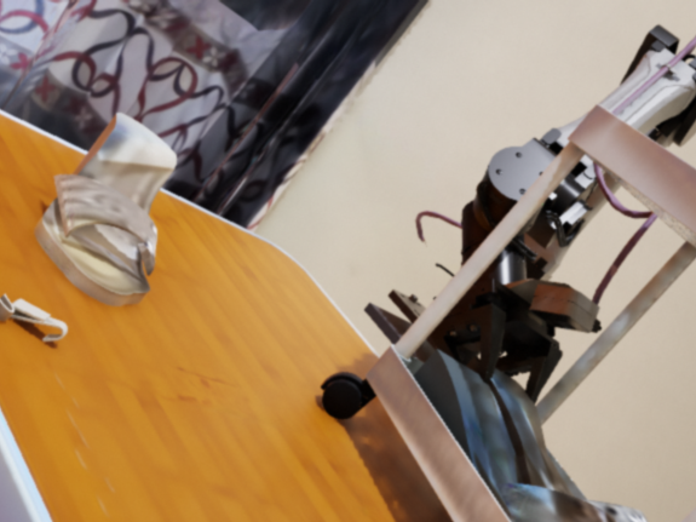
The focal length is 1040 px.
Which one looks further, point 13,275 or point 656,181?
point 656,181

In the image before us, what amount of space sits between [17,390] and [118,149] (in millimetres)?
338

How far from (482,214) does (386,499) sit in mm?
267

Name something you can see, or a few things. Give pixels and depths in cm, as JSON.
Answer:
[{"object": "sandal", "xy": [114, 176], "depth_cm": 83.3}]

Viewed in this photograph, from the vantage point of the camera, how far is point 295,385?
2.837 ft

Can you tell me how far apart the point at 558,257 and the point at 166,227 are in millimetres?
445

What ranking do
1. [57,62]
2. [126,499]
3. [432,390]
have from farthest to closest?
[57,62]
[432,390]
[126,499]

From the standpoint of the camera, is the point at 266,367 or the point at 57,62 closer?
the point at 266,367

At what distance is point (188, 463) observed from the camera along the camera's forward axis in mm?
618

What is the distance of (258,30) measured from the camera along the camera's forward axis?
1772 mm

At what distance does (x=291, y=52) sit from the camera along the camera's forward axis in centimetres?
175.0

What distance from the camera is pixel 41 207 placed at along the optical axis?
79.9 centimetres

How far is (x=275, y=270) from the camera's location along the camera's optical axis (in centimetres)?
112.7

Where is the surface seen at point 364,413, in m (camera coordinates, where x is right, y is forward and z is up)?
(0.015, 0.930, -0.137)

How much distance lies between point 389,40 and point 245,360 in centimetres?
97.7

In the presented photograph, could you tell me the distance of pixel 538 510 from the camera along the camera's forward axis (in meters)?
0.70

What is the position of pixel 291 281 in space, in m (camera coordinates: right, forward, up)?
(-0.062, 1.134, -0.023)

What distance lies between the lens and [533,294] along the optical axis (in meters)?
0.90
